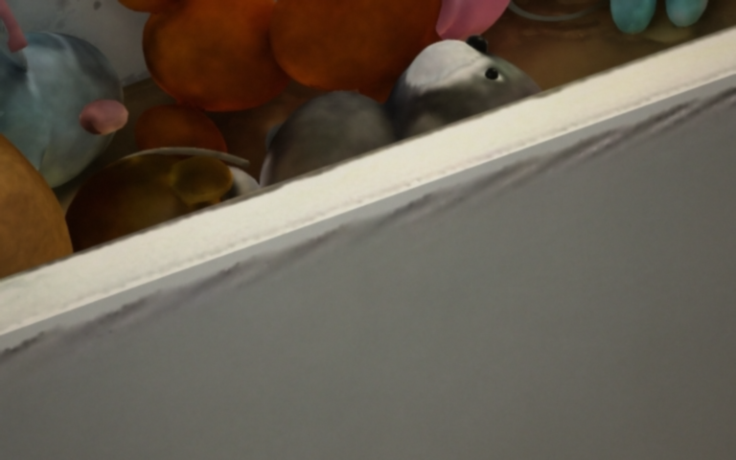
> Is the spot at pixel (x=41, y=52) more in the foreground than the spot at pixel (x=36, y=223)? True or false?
False
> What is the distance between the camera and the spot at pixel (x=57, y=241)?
Somewhere near 34.8 cm.
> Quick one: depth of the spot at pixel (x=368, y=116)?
Estimated at 38.9 cm.
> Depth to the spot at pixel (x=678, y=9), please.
I'd estimate 46.2 cm.
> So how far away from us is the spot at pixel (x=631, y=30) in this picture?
46.5 cm or so.
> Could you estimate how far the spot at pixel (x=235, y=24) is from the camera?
Somewhere near 43.4 cm.
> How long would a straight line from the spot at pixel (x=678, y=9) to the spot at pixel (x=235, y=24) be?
Roughly 10.9 cm in a straight line.
